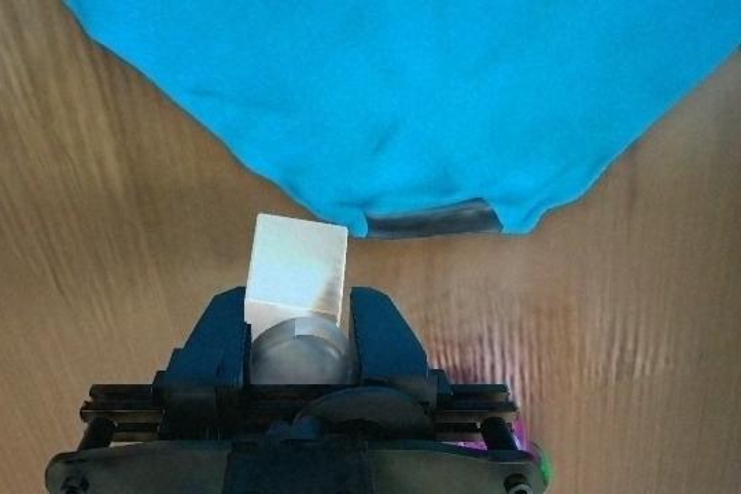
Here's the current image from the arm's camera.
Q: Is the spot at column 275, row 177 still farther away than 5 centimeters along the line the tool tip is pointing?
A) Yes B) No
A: A
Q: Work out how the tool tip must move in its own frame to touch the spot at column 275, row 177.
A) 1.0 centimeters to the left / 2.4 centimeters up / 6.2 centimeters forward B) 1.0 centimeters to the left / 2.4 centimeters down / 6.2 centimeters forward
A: A
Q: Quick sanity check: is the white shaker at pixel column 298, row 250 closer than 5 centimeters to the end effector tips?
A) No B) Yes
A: B
